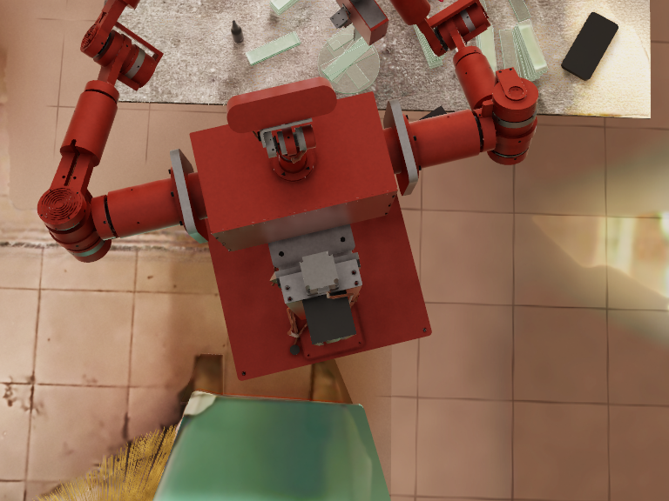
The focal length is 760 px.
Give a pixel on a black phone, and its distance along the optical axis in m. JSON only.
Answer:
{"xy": [585, 44], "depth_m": 1.714}

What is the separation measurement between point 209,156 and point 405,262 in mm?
1065

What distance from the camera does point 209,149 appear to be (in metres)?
1.205

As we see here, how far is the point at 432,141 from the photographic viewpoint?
1260 mm

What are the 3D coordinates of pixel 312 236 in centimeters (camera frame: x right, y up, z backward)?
(-4.2, 2.7, -141.6)

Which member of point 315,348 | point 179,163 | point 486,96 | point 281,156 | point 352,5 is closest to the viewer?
point 281,156

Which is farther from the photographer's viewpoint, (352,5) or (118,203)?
(352,5)

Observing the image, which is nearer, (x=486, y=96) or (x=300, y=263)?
(x=300, y=263)

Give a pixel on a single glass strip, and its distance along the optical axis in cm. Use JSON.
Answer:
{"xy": [348, 36], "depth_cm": 166.0}

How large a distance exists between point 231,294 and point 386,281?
0.444 metres

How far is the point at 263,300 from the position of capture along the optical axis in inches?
84.85

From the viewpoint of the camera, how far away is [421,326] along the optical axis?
7.050ft

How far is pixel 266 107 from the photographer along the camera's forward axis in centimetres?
104.0

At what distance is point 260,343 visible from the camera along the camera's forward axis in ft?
7.020

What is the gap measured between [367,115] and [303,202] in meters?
0.174

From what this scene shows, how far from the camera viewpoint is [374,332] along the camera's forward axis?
2.146 m

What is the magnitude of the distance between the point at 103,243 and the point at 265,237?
279 millimetres

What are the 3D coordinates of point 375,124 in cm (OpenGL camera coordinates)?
(6.6, 20.1, -121.2)

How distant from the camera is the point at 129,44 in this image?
1.344 m
